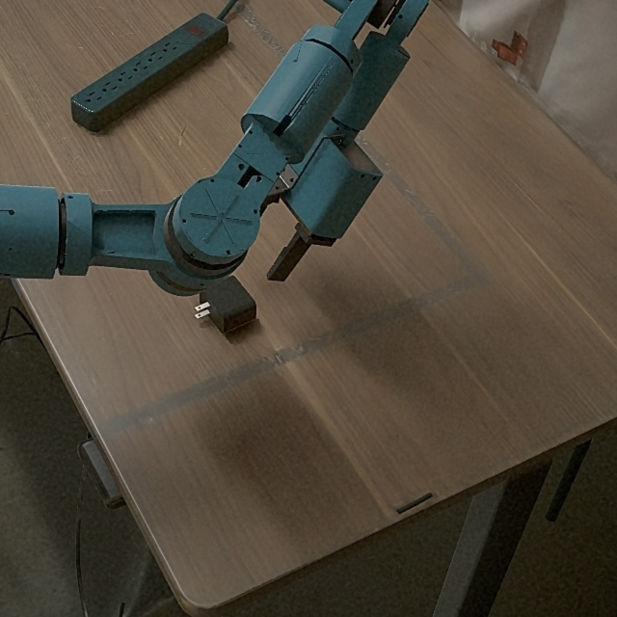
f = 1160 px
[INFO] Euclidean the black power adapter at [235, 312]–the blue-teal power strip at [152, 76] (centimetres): 41
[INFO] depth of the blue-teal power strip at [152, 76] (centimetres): 151
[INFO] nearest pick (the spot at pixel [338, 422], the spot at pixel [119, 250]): spot at pixel [119, 250]
